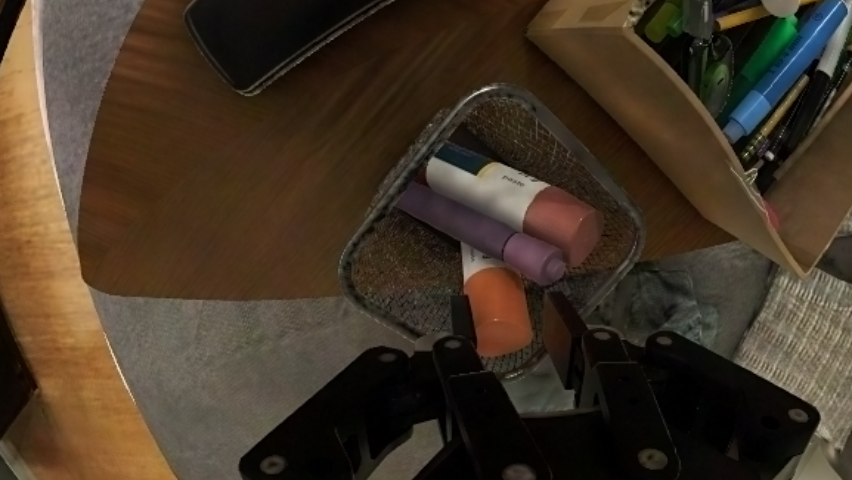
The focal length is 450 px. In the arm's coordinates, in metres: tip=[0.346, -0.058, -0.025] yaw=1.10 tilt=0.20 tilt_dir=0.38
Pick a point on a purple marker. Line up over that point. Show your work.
Purple marker: at (464, 216)
Going straight down, the gripper lands at: (496, 299)
Offset right in the image ~ -0.006 m
Offset up in the image ~ 0.025 m
Image right, in the arm's axes = (cos(yaw), sin(yaw)) = (cos(1.10), sin(1.10)) = (0.454, 0.891)
Image up, in the arm's axes = (-sin(yaw), cos(yaw)) = (-0.891, 0.454)
Move = offset right * image right + offset up * image up = -0.006 * (0.454, 0.891) + 0.025 * (-0.891, 0.454) = (-0.025, 0.006) m
New position = tip + move = (0.346, -0.058) + (-0.025, 0.006) = (0.321, -0.052) m
Distance to move = sqrt((-0.025)**2 + 0.006**2) = 0.026 m
Lined up to begin with (within 0.02 m)? 0.026 >= 0.02, so no
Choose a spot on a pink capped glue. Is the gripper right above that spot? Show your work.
Pink capped glue: at (493, 186)
Going straight down, the gripper lands at: (496, 299)
Offset right in the image ~ 0.007 m
Offset up in the image ~ 0.039 m
Image right, in the arm's axes = (cos(yaw), sin(yaw)) = (cos(1.10), sin(1.10)) = (0.454, 0.891)
Image up, in the arm's axes = (-sin(yaw), cos(yaw)) = (-0.891, 0.454)
Move = offset right * image right + offset up * image up = 0.007 * (0.454, 0.891) + 0.039 * (-0.891, 0.454) = (-0.032, 0.024) m
New position = tip + move = (0.346, -0.058) + (-0.032, 0.024) = (0.314, -0.034) m
Distance to move = sqrt((-0.032)**2 + 0.024**2) = 0.040 m
Lined up (within 0.02 m)? 0.040 >= 0.02, so no
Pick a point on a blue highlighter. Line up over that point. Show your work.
Blue highlighter: at (833, 16)
Going straight down, the gripper lands at: (496, 299)
Offset right in the image ~ 0.226 m
Offset up in the image ~ 0.147 m
Image right, in the arm's axes = (cos(yaw), sin(yaw)) = (cos(1.10), sin(1.10)) = (0.454, 0.891)
Image up, in the arm's axes = (-sin(yaw), cos(yaw)) = (-0.891, 0.454)
Move = offset right * image right + offset up * image up = 0.226 * (0.454, 0.891) + 0.147 * (-0.891, 0.454) = (-0.028, 0.268) m
New position = tip + move = (0.346, -0.058) + (-0.028, 0.268) = (0.318, 0.210) m
Distance to move = sqrt((-0.028)**2 + 0.268**2) = 0.269 m
Lined up to begin with (within 0.02 m)? 0.269 >= 0.02, so no
